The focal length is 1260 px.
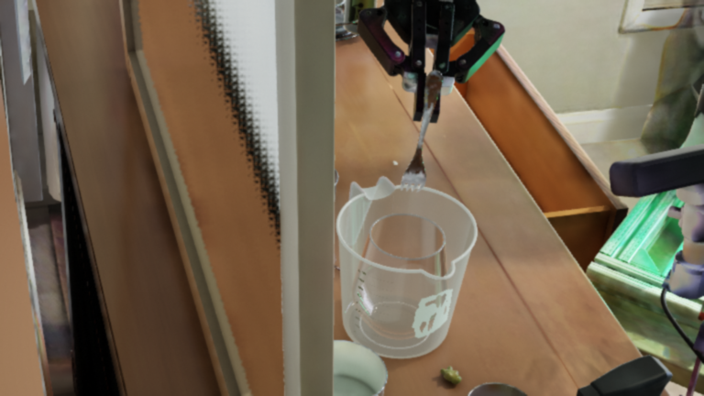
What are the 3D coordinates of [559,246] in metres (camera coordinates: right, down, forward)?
(0.225, 0.052, 1.366)

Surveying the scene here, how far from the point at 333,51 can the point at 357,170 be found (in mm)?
853

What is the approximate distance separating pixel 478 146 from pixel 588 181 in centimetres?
25.2

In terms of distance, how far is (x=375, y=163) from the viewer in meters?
1.472

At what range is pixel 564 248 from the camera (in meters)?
1.362

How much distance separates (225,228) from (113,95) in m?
0.593

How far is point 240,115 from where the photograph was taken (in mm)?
848

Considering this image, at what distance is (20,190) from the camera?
2762 mm

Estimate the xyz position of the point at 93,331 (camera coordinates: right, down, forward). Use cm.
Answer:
(-34.4, 17.7, 167.7)

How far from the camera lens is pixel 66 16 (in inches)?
67.48

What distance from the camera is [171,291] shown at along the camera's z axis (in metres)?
1.257

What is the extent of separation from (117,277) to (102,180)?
174 mm

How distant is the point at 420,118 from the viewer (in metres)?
1.077

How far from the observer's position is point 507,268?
1327 millimetres

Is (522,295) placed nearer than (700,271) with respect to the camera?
No

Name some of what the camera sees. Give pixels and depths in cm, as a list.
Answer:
- silver fork (417, 170): 112.4 cm

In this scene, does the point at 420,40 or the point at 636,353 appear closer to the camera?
the point at 420,40

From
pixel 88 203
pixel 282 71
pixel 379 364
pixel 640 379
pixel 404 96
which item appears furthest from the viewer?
pixel 404 96
